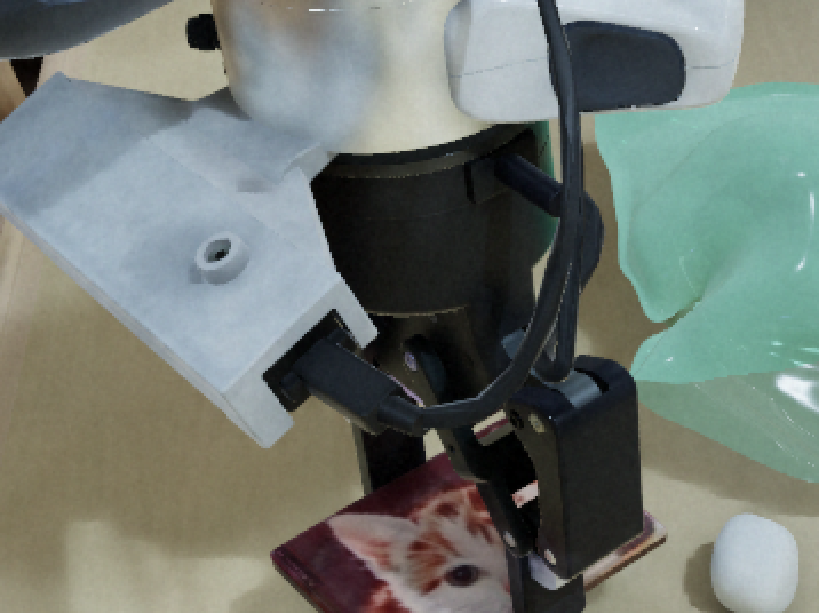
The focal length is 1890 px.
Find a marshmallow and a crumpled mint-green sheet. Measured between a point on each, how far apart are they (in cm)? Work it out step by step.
Marshmallow: pixel (762, 566), depth ~ 58.2 cm
Crumpled mint-green sheet: pixel (794, 213), depth ~ 61.0 cm
Offset across the image ~ 11.0 cm
Depth offset = 61.0 - 58.2 = 2.8 cm
Straight-line distance = sqrt(offset across the image**2 + depth offset**2) = sqrt(11.0**2 + 2.8**2) = 11.4 cm
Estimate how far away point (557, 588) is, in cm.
54.3
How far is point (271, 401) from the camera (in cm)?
40.3
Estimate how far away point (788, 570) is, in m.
0.585
